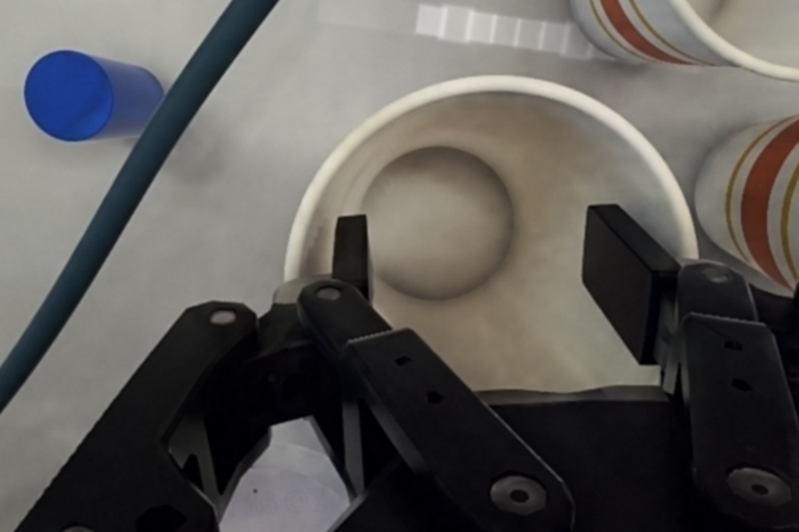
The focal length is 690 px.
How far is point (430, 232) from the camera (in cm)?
25.5
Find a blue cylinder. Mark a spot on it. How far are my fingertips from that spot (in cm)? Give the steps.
Where the fingertips would meet: at (475, 242), depth ≈ 17.2 cm
Blue cylinder: at (106, 107), depth ≈ 22.4 cm
Ahead = object depth - fingertip depth = 22.4 - 17.2 = 5.2 cm
Right of the fingertips ≈ -11.1 cm
Down from the fingertips ≈ -4.3 cm
Distance = √(ahead² + right² + down²) = √(5.2² + (-11.1)² + (-4.3)²) = 13.0 cm
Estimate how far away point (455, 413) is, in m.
0.085
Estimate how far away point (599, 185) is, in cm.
17.5
